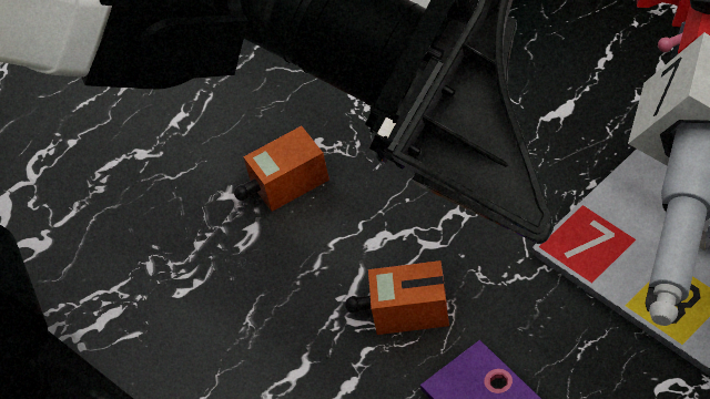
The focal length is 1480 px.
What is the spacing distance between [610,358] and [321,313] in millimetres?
186

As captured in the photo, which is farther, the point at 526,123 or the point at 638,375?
the point at 526,123

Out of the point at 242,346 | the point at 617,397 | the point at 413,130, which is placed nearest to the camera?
the point at 413,130

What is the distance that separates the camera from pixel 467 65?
720 mm

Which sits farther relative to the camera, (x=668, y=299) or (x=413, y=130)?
(x=413, y=130)

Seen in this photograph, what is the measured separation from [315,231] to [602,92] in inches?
8.88

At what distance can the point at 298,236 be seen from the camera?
38.93 inches

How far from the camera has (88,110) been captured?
1.086m

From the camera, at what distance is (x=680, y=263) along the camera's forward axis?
58.8 centimetres

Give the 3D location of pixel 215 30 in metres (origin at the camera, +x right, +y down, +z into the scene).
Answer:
(-0.067, -0.082, 0.716)

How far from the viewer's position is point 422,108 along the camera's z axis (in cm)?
70.0

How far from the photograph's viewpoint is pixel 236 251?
98.8 centimetres

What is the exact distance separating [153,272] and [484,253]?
0.723 feet

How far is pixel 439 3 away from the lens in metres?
0.722

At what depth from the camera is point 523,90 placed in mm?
1043

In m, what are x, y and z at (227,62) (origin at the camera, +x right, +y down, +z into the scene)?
(-0.063, -0.068, 0.734)

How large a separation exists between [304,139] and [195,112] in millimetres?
109
